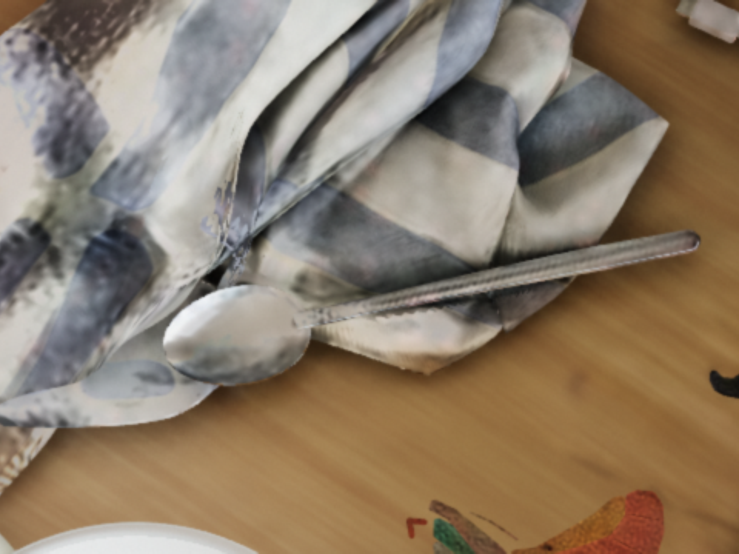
Seen from the camera, the white cable at (733, 22) lies at a depth of 76.1 centimeters.
The camera sees point (177, 450) at a depth of 72.5 centimeters.
The distance from the camera to the metal spoon at (205, 330) comes out to 72.3 centimeters.
The actual distance between the metal spoon at (205, 330) and point (39, 473) is close to 6.2 centimeters.
